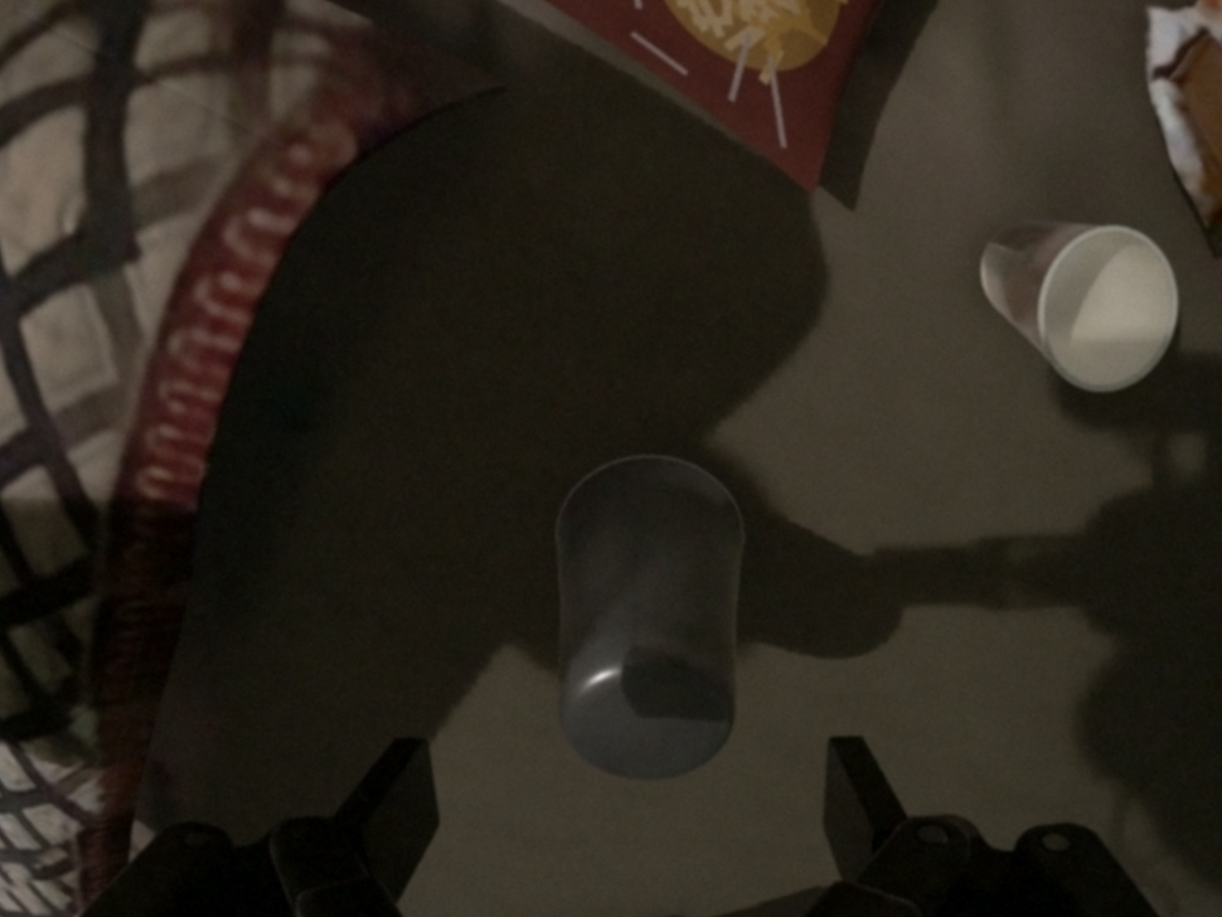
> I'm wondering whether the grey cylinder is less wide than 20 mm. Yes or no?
no
